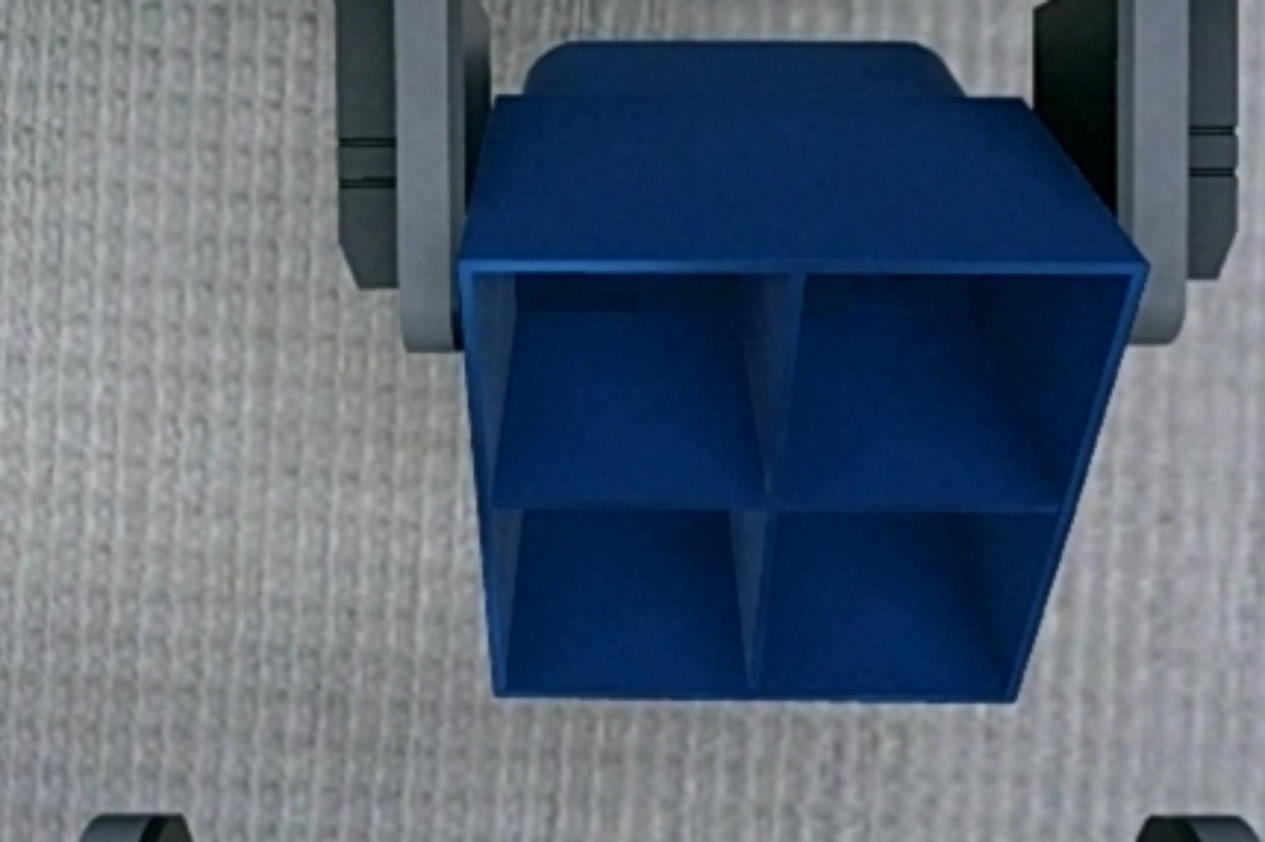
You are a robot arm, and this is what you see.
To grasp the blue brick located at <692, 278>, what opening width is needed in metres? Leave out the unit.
0.064
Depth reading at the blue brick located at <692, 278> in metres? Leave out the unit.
0.143
